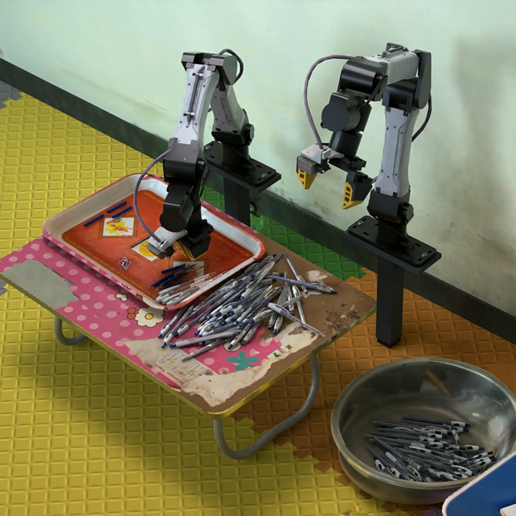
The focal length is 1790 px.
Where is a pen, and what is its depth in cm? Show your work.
Location: (325, 288)
Opposite edges: (271, 275), (337, 291)
Size in pixels = √((337 - 271)² + (291 - 275)²) = 68 px
Physical size ≈ 14.3 cm
Depth = focal length × physical size / size in pixels = 1790 × 14.3 / 68 = 376.4 cm
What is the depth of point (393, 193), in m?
3.767
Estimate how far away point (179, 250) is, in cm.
390.8
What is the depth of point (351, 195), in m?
3.469
